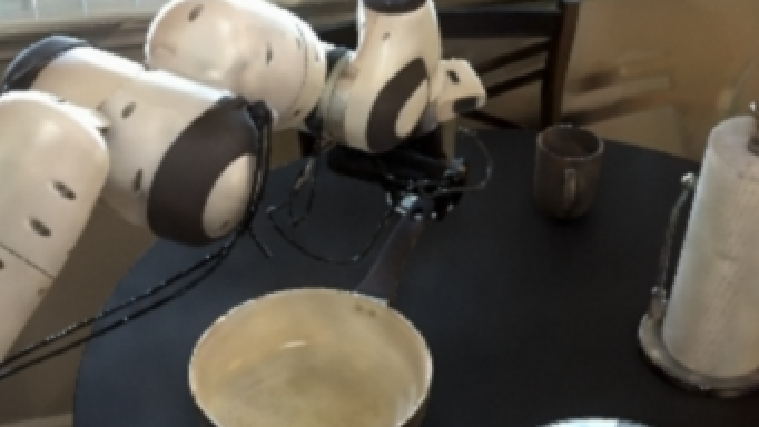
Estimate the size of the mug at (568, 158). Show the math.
Physical span ≈ 12.9 cm
Opposite edges: (565, 217), (571, 124)
Span in the image = √((571 - 565)² + (217 - 124)²) = 93 px
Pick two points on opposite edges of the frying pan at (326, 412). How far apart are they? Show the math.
Physical span ≈ 26.1 cm
Opposite edges: (196, 347), (429, 350)
Span in the image = √((429 - 196)² + (350 - 347)²) = 233 px
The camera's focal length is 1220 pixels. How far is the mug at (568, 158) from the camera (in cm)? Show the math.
Distance = focal length · physical span / span in the image = 1220 · 12.9 / 93 = 169.2 cm
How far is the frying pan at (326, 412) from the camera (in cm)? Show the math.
Distance = focal length · physical span / span in the image = 1220 · 26.1 / 233 = 136.7 cm
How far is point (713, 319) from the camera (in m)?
1.375
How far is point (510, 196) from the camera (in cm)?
173.2
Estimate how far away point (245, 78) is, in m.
0.951
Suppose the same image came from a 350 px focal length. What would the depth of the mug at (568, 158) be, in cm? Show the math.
Distance = focal length · physical span / span in the image = 350 · 12.9 / 93 = 48.5 cm
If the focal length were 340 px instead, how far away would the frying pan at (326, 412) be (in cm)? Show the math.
Distance = focal length · physical span / span in the image = 340 · 26.1 / 233 = 38.1 cm
